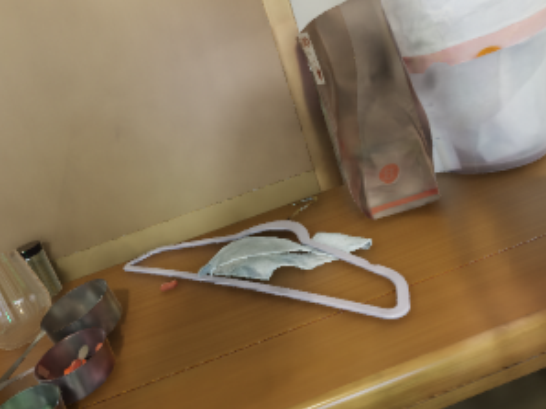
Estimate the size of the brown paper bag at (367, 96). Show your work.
True size: about 27.9 cm
Endpoints: (335, 5), (408, 209)
Size in the image = sqrt((408 - 335)^2 + (209 - 5)^2) = 217 px
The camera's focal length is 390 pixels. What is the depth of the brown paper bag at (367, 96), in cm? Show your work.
Distance from the camera = focal length * true size / size in the image = 390 * 27.9 / 217 = 50.1 cm
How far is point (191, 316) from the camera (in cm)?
44.8
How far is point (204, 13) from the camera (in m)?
0.616
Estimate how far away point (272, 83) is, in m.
0.643
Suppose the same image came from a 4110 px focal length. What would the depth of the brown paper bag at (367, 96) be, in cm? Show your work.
Distance from the camera = focal length * true size / size in the image = 4110 * 27.9 / 217 = 528.4 cm
